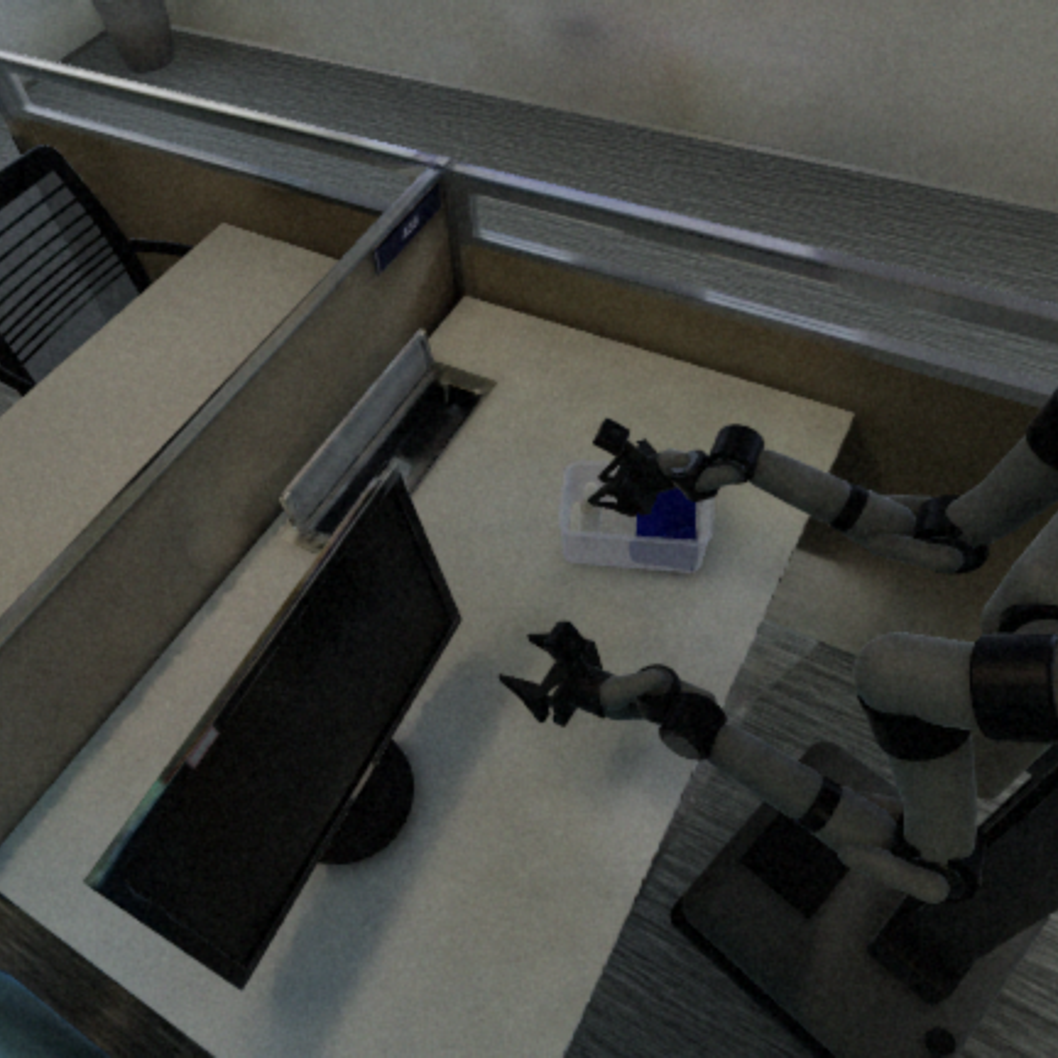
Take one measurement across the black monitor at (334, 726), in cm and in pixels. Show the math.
Actual span ~ 56.4 cm
Endpoints: (176, 946), (443, 576)
Span in the image = sqrt((443 - 176)**2 + (946 - 576)**2) = 456 px
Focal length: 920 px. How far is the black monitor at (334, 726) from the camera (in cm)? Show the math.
Distance = focal length * actual span / span in the image = 920 * 56.4 / 456 = 113.8 cm
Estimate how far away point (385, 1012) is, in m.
1.144
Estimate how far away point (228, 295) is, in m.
2.041
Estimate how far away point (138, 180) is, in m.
2.299
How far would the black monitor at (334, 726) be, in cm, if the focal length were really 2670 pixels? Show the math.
Distance = focal length * actual span / span in the image = 2670 * 56.4 / 456 = 330.2 cm
